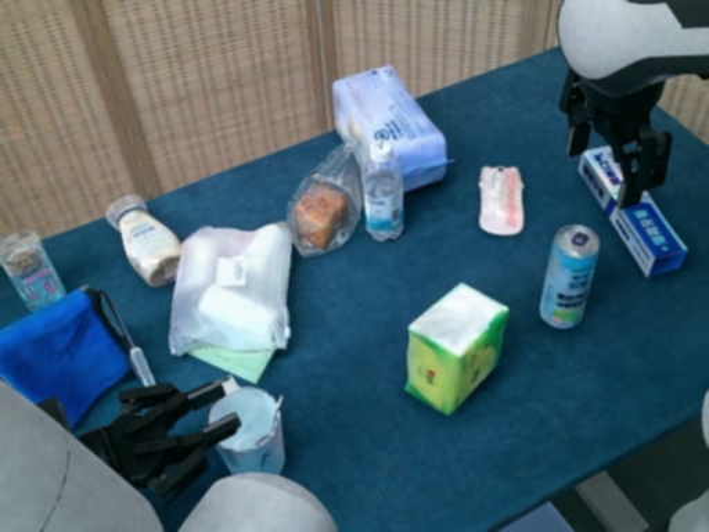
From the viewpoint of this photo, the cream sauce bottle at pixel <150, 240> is 113.5 cm away.
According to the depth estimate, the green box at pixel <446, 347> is 89.0 cm from the camera.
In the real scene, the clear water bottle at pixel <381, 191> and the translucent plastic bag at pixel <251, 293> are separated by 22.3 cm, point to point.
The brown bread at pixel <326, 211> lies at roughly 112.8 cm from the camera.
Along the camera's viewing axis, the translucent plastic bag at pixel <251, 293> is 104.8 cm out.
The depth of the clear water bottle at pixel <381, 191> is 108.6 cm.
